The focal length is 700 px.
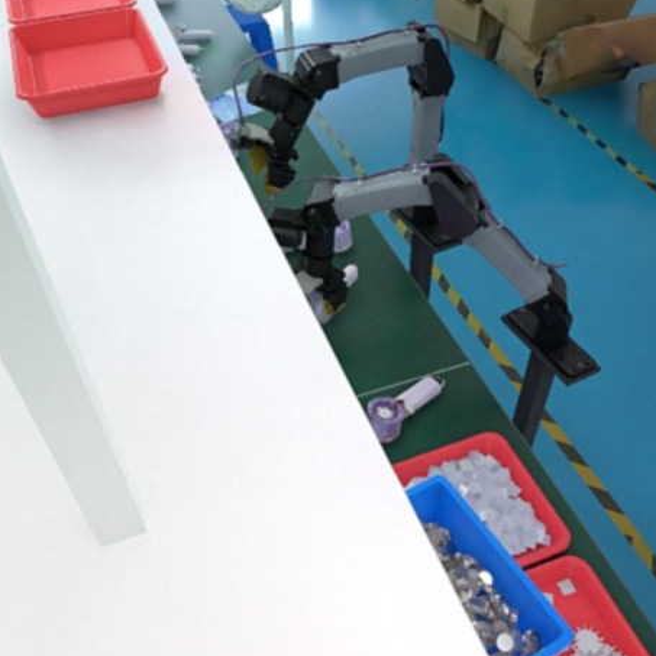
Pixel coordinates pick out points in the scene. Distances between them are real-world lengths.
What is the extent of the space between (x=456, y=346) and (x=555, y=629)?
0.63m

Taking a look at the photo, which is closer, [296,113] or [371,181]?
[371,181]

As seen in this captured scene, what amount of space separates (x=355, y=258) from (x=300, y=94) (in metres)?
0.42

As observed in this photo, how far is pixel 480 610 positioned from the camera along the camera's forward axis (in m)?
0.95

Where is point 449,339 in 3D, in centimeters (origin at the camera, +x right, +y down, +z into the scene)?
(25.1, 2.4, 144.2)

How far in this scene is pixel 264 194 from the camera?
6.008ft

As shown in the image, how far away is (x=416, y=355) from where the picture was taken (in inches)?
55.63

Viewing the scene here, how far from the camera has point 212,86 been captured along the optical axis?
2.27m

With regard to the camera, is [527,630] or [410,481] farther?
[410,481]

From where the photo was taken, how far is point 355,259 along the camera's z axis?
1.63 meters

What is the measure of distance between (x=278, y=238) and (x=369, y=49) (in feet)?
1.30

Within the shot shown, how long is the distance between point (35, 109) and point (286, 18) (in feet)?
5.38

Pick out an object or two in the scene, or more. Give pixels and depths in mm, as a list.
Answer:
- red tray (87, 65): 1280 mm
- lavender handheld fan (388, 430): 1234 mm

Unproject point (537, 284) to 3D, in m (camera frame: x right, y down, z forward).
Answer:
(0.383, -0.079, 1.275)

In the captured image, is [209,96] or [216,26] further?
[216,26]

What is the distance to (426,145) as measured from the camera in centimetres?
151.7

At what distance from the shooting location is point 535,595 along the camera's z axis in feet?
3.06

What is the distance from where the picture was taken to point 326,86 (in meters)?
1.31
